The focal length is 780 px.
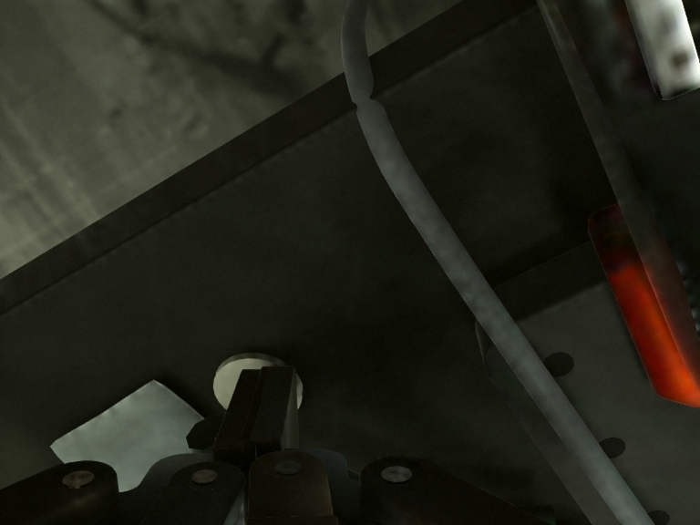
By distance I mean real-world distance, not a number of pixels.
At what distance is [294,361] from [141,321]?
3.5cm

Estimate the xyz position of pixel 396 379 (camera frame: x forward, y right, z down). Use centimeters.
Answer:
(17.9, 1.1, 2.7)

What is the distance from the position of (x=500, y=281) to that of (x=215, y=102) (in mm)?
793

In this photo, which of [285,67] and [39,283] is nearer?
[39,283]

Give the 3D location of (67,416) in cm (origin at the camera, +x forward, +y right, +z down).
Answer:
(18.7, -6.7, 3.7)

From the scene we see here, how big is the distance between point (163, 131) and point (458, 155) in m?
0.83

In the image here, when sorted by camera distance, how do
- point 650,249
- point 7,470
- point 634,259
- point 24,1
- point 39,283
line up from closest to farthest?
point 650,249
point 634,259
point 39,283
point 7,470
point 24,1

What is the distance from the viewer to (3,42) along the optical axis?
868mm

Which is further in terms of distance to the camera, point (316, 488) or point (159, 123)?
point (159, 123)

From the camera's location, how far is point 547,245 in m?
0.16

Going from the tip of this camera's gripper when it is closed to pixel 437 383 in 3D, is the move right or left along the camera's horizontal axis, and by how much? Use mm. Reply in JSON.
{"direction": "right", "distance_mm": 38}

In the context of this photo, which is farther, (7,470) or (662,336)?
(7,470)

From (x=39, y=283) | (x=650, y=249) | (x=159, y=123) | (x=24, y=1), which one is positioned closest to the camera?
(x=650, y=249)

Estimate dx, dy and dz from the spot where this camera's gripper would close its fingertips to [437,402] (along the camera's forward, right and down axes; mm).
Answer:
(11, 38, 1)

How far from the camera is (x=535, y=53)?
0.13 meters

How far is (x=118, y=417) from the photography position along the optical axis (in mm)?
183

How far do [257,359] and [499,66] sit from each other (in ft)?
0.27

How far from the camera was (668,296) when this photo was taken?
0.371 ft

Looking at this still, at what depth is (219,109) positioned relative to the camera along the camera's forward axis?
0.92 meters

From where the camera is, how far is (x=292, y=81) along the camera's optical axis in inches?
35.28

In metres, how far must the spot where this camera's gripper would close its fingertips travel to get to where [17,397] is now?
0.06

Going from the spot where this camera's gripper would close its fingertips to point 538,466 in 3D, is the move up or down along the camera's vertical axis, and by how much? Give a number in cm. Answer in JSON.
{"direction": "down", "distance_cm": 1.9}

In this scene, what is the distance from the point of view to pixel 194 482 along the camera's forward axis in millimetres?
126

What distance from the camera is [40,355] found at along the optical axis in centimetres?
17.5

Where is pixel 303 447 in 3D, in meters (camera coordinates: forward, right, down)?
(0.193, -0.011, 0.045)

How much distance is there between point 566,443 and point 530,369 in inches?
0.65

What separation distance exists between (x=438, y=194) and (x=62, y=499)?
0.08 metres
